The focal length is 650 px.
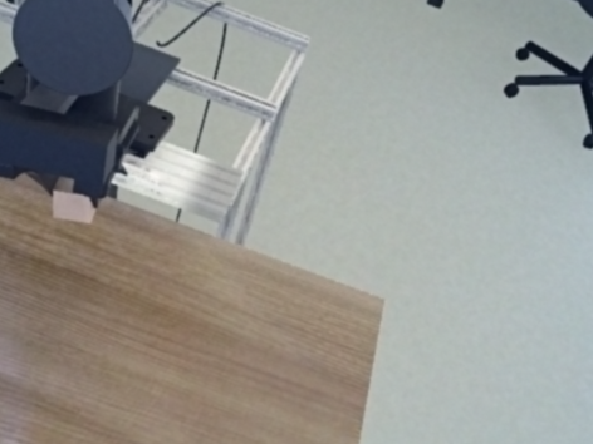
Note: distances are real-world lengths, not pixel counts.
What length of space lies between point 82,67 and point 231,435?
0.35 m

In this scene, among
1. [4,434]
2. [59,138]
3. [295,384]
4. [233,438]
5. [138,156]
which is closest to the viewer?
[59,138]

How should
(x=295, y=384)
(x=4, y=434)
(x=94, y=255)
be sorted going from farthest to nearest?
(x=94, y=255) > (x=295, y=384) > (x=4, y=434)

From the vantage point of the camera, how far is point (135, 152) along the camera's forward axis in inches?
29.55

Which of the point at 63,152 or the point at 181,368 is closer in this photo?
the point at 63,152

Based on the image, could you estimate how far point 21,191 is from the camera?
682 mm

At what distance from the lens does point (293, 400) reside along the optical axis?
0.60 meters

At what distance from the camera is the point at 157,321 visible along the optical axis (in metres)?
0.62

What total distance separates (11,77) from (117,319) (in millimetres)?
339

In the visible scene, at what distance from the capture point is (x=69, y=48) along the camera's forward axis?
329 mm

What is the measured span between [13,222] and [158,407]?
0.807 feet

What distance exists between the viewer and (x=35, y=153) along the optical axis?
35.2 centimetres

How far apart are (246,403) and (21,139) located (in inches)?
12.90

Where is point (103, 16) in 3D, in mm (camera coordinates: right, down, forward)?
(-95, -101, 324)

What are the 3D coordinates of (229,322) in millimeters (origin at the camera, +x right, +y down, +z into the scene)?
(-66, 99, 637)

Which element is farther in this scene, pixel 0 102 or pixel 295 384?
pixel 295 384

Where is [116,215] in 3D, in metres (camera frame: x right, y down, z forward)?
(-0.192, -0.007, 0.694)

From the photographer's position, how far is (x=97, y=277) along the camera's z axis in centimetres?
63.2

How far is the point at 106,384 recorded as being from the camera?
1.834 feet

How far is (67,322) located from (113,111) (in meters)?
0.24

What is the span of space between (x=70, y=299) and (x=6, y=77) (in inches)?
12.01

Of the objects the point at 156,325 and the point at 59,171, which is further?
the point at 156,325

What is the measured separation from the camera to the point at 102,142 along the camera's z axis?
0.35 metres
